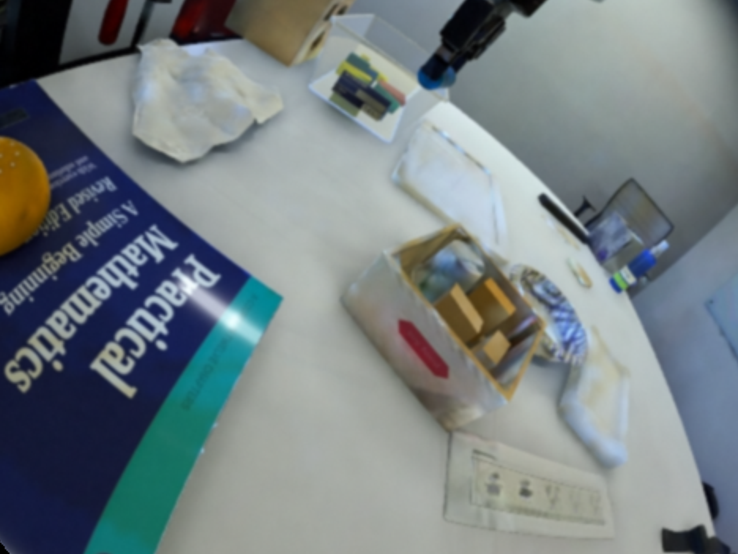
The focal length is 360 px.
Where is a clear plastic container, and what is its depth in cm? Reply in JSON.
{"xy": [361, 60], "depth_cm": 45.5}
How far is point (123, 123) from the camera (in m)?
0.221
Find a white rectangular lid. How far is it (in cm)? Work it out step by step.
Location: (478, 196)
Endpoints: (406, 147), (505, 224)
Size in the image = sqrt((505 - 406)^2 + (224 - 147)^2) = 125 px
Actual size: about 20.6 cm
Depth = focal length * actual size / size in the image = 360 * 20.6 / 125 = 59.3 cm
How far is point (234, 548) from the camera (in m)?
0.106
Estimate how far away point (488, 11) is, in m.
0.293
